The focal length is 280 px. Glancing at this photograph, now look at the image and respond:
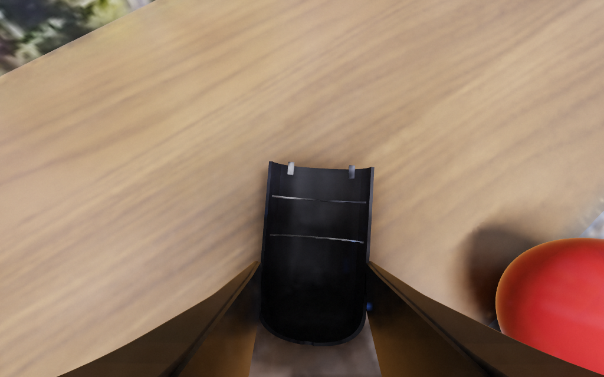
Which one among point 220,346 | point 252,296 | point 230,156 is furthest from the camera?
point 230,156

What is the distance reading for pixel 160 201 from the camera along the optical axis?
5.59 inches

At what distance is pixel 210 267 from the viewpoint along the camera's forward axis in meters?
0.131

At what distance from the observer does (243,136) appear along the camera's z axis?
15.4cm

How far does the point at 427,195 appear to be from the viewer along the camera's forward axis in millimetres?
142

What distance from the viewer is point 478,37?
176 mm

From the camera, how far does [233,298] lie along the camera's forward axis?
0.231 feet

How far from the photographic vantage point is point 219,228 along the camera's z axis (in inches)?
5.40

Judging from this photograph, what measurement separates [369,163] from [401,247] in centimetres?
4.5

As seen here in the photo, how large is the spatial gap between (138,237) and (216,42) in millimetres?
124

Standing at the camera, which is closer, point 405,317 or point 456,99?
point 405,317

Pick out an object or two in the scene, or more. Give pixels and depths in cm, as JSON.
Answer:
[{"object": "battery cover", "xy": [330, 209], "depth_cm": 11.9}]

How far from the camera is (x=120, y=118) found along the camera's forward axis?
15.8 centimetres

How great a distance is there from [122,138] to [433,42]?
191 millimetres

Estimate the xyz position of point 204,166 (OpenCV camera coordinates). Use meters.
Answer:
(-0.051, -0.012, 0.148)

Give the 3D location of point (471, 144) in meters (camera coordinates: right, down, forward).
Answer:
(0.091, -0.024, 0.151)

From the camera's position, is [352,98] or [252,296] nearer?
[252,296]

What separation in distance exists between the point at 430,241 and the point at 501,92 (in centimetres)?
10.0
